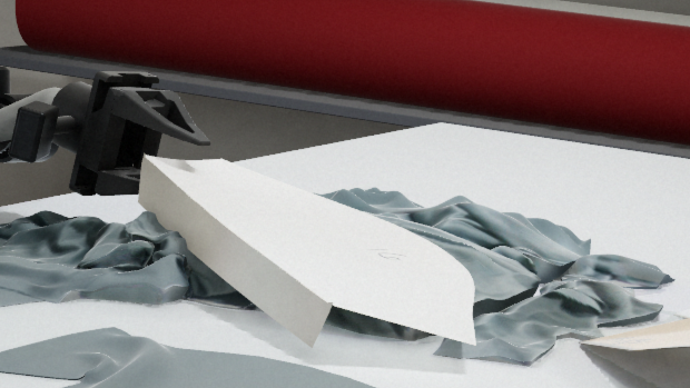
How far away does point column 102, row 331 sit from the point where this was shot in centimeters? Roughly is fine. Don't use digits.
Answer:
one hundred fifty-eight centimetres
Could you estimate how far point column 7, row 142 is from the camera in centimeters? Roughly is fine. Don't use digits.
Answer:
one hundred ninety-three centimetres
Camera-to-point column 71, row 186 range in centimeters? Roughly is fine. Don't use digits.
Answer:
one hundred eighty-eight centimetres
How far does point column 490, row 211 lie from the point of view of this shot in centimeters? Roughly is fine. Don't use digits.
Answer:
one hundred ninety-three centimetres
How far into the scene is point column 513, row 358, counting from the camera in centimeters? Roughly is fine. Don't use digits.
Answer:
one hundred sixty centimetres
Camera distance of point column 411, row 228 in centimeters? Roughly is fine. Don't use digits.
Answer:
one hundred eighty-four centimetres
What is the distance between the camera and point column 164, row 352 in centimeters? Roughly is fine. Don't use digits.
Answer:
one hundred fifty-two centimetres
